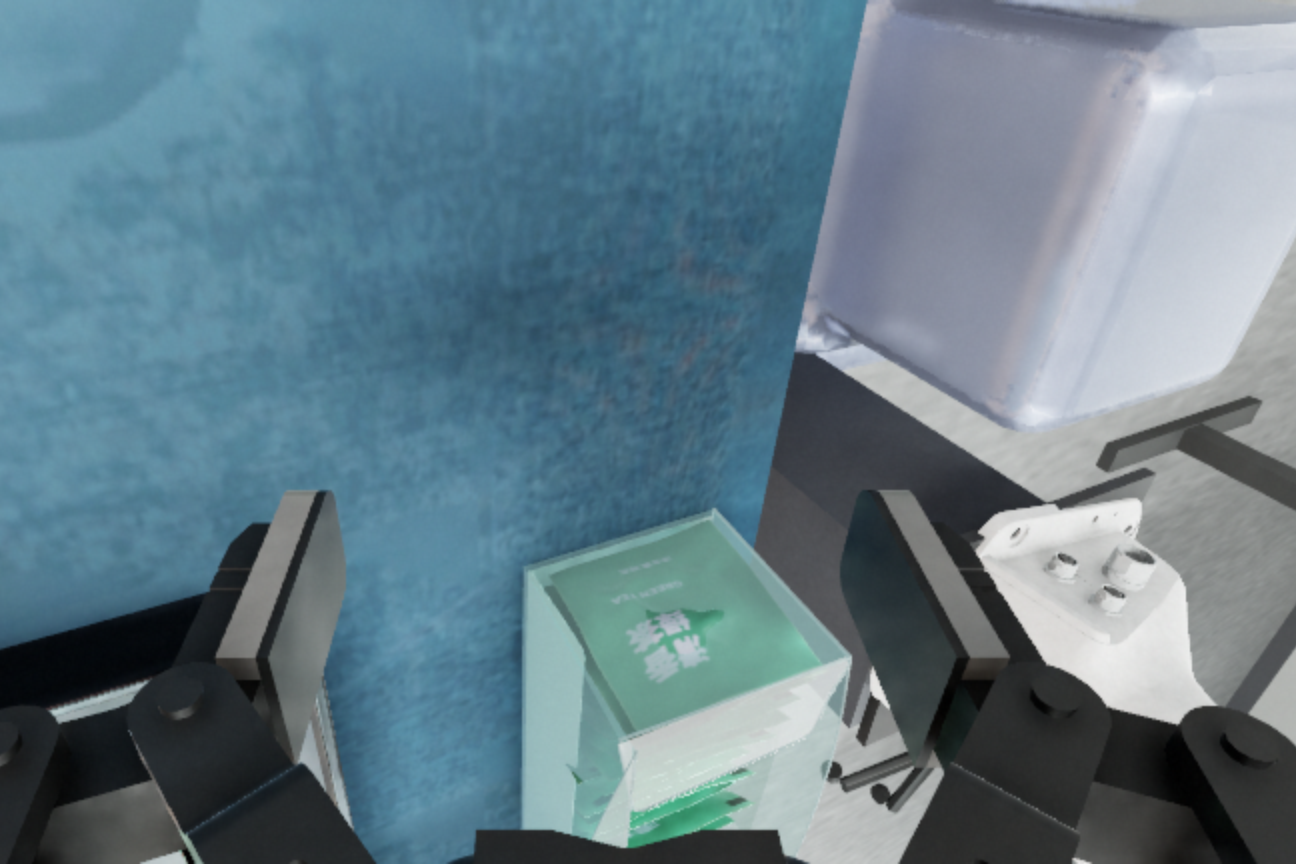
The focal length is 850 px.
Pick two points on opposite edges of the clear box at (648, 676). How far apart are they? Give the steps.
Actual span ≈ 13.5 cm
Edges: (522, 669), (847, 688)
Span in the image = √((847 - 522)² + (688 - 669)²) = 326 px
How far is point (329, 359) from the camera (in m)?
0.267
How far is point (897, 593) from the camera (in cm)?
12.3
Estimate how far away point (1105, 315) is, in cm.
41.3
